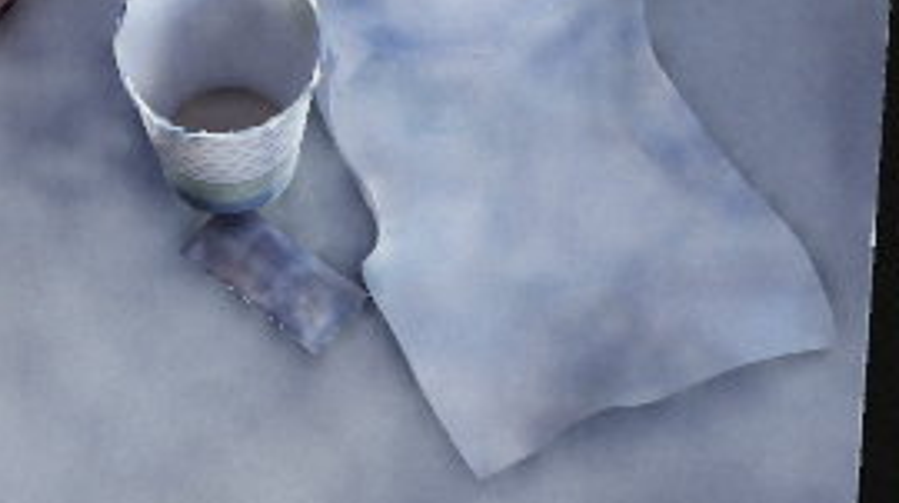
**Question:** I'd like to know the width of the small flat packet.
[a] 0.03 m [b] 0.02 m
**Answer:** [a] 0.03 m

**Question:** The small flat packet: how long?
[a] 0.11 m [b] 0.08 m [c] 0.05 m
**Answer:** [b] 0.08 m

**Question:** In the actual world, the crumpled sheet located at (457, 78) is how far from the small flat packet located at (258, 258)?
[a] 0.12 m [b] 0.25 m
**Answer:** [a] 0.12 m

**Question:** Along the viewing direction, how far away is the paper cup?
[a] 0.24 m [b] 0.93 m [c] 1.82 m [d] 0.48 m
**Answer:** [c] 1.82 m

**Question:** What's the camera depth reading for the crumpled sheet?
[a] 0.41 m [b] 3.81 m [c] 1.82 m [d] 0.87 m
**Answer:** [c] 1.82 m

